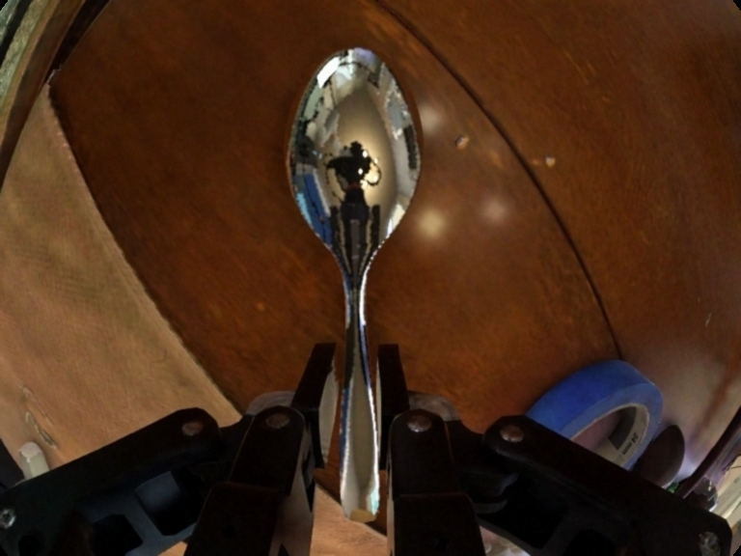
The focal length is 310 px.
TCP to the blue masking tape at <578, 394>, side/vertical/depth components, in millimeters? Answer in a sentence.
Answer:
Using the gripper's own axes, the move from the fingertips to the blue masking tape at <578, 394> is 109 mm right, 32 mm down and 14 mm forward.
